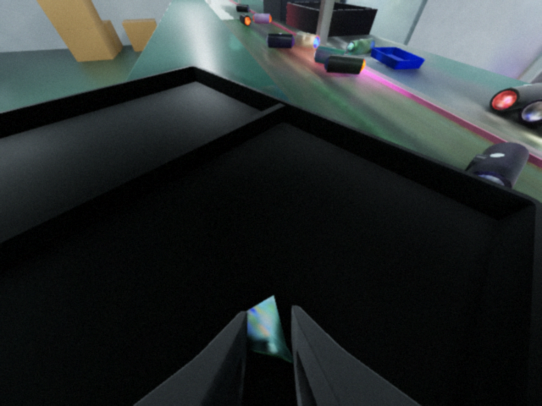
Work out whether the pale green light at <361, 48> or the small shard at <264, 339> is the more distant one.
pale green light

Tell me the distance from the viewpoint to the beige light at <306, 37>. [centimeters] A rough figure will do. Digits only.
72

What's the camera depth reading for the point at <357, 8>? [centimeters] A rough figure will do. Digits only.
95

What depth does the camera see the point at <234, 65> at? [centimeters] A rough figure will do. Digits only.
60

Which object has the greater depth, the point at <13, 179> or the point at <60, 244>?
point at <13, 179>

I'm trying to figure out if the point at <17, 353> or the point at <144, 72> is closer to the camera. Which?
point at <17, 353>

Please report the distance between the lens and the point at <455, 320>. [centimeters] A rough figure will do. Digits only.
10

